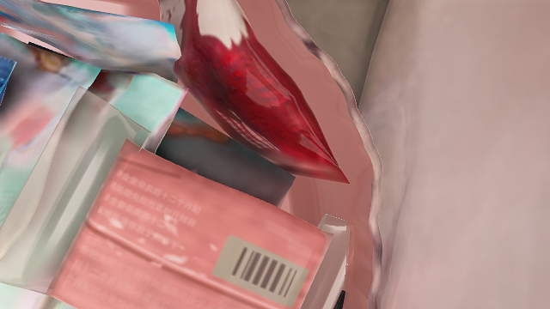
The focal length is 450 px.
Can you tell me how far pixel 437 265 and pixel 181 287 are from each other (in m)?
0.07

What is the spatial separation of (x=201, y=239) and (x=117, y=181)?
0.03m

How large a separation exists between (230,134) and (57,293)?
0.257 feet

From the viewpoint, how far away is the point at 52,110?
15.5 cm

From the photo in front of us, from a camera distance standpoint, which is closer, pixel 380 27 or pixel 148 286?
pixel 148 286

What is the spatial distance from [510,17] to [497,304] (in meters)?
0.07

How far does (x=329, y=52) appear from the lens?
215 millimetres

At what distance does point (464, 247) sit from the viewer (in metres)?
0.10

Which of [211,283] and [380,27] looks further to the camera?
[380,27]

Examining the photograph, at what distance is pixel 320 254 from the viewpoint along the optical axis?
5.90 inches

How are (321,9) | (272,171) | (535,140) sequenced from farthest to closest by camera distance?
(321,9)
(272,171)
(535,140)

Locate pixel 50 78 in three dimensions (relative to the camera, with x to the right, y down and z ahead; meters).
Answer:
(-0.079, -0.027, 0.159)

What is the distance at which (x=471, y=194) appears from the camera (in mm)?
105

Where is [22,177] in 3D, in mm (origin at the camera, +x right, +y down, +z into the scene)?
(-83, 8, 150)

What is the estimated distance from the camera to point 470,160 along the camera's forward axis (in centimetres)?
10.9

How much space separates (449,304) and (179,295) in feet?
0.26

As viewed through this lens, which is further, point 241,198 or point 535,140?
point 241,198

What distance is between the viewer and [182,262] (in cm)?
13.8

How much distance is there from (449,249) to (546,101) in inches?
1.57

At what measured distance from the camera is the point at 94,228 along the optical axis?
0.14m

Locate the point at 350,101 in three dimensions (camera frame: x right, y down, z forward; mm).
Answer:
(22, -16, 134)

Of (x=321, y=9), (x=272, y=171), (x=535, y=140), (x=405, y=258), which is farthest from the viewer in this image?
(x=321, y=9)

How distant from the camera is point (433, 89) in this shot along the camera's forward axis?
0.456 feet
